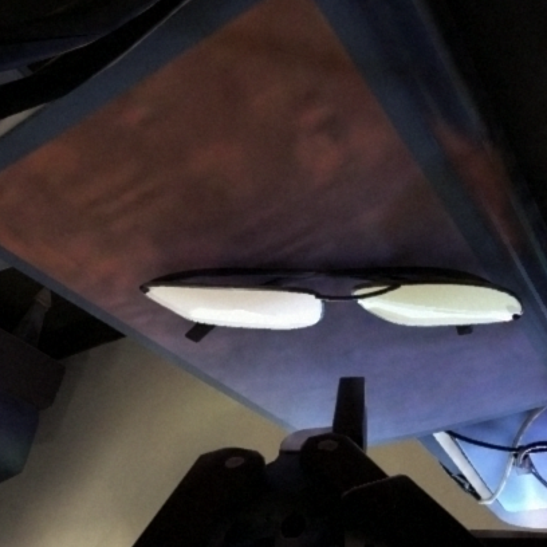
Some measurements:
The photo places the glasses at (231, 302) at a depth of 19.6 centimetres.
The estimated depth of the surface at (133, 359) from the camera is 140.7 centimetres.
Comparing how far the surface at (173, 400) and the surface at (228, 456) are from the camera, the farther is the surface at (173, 400).
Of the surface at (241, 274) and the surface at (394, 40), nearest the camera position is the surface at (394, 40).
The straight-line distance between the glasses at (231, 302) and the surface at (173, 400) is 109.5 centimetres.
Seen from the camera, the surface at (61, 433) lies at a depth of 139.2 centimetres.
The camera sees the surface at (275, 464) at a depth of 12.0 centimetres.
